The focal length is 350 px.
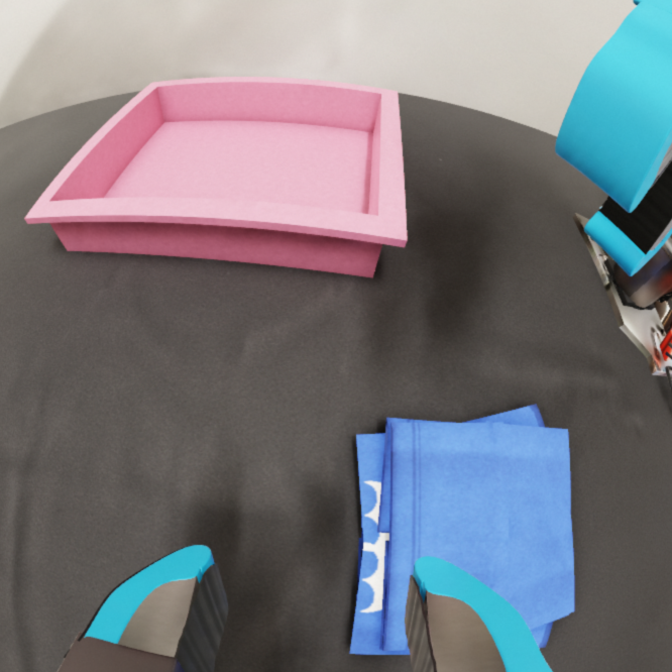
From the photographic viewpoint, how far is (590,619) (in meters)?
0.171

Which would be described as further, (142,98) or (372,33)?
(372,33)

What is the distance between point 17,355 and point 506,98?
32.57 inches

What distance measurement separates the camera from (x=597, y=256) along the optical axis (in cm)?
35.9

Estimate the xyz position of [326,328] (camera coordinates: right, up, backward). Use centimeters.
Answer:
(-0.8, 0.6, -28.2)

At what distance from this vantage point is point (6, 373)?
0.229 metres

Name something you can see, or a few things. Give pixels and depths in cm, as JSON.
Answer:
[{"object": "tub", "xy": [202, 151], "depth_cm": 38.2}]

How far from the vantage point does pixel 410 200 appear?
370 millimetres

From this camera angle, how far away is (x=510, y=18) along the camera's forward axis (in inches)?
14.29

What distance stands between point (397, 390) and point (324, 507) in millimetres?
102

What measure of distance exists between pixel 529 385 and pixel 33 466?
428 millimetres

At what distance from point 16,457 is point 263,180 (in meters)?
0.370

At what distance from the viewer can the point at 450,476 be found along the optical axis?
20.4cm

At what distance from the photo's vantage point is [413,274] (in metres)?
0.317

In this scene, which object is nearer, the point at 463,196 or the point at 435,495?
the point at 435,495

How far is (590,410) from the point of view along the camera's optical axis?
26.6 cm

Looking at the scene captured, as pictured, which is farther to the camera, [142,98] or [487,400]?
[142,98]

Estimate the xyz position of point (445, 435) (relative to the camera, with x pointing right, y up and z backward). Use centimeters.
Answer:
(7.2, -6.5, -21.7)
